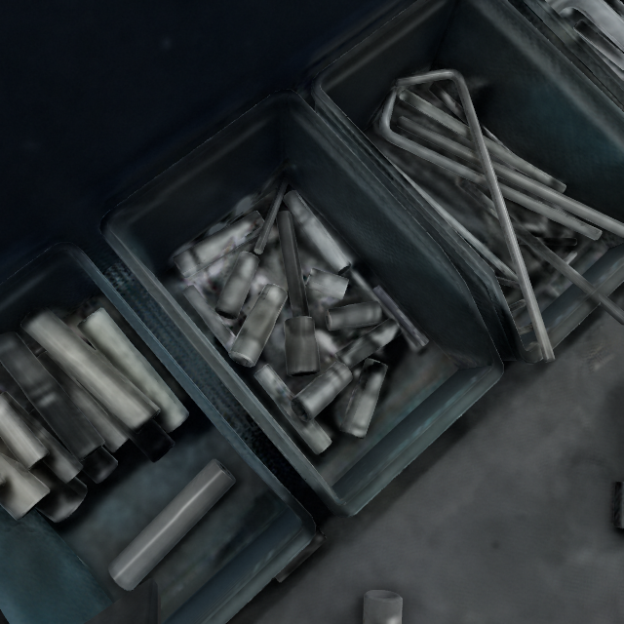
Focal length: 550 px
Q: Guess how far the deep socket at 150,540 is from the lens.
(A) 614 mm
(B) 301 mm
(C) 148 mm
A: B
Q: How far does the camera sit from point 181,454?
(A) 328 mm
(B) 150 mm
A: A
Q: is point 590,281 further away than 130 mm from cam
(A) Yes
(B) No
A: A
